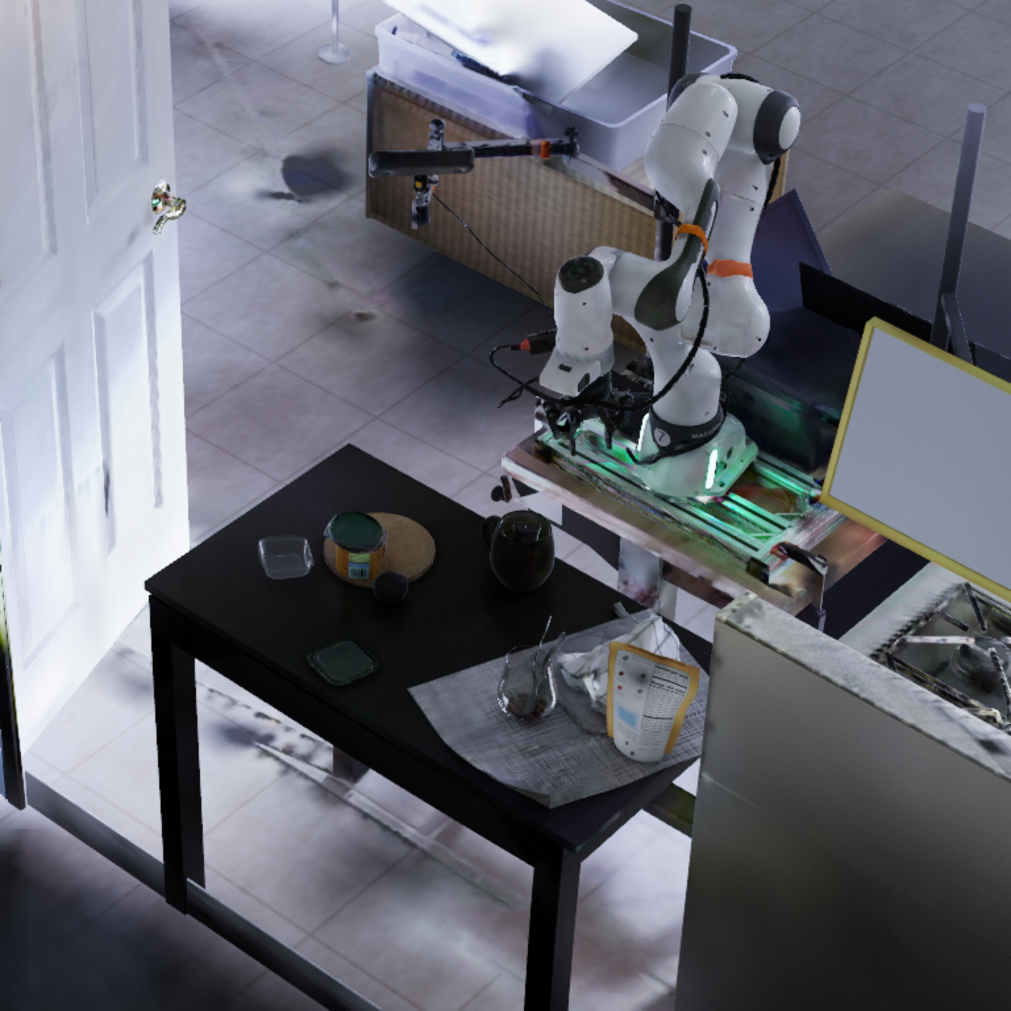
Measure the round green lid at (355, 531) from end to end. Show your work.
Real span ≈ 8.6 cm
Edges: (329, 531), (381, 531)
Apparent span = 381 - 329 = 52 px
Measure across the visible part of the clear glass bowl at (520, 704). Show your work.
Real span ≈ 11.7 cm
Edges: (527, 645), (527, 721)
Apparent span = 721 - 645 = 76 px
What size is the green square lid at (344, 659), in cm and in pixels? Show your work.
Real span ≈ 8.9 cm
Edges: (318, 671), (368, 650)
Apparent span = √((368 - 318)² + (671 - 650)²) = 54 px
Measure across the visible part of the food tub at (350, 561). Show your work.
Real span ≈ 9.2 cm
Edges: (338, 570), (386, 545)
Apparent span = √((386 - 338)² + (570 - 545)²) = 54 px
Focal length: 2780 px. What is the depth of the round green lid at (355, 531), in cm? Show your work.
Distance = focal length × real span / apparent span = 2780 × 8.6 / 52 = 459.8 cm
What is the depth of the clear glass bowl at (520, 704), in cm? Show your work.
Distance = focal length × real span / apparent span = 2780 × 11.7 / 76 = 428.0 cm
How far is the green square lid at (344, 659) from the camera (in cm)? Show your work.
Distance = focal length × real span / apparent span = 2780 × 8.9 / 54 = 458.2 cm
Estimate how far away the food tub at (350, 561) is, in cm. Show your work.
Distance = focal length × real span / apparent span = 2780 × 9.2 / 54 = 473.6 cm
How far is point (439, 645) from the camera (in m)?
4.438
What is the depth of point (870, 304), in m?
4.834
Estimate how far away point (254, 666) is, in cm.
443.2
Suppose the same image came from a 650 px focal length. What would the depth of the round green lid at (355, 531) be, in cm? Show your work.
Distance = focal length × real span / apparent span = 650 × 8.6 / 52 = 107.5 cm
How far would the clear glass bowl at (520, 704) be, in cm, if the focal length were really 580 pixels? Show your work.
Distance = focal length × real span / apparent span = 580 × 11.7 / 76 = 89.3 cm
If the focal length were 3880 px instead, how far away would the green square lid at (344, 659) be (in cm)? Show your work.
Distance = focal length × real span / apparent span = 3880 × 8.9 / 54 = 639.5 cm
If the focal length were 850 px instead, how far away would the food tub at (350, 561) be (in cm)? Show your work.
Distance = focal length × real span / apparent span = 850 × 9.2 / 54 = 144.8 cm
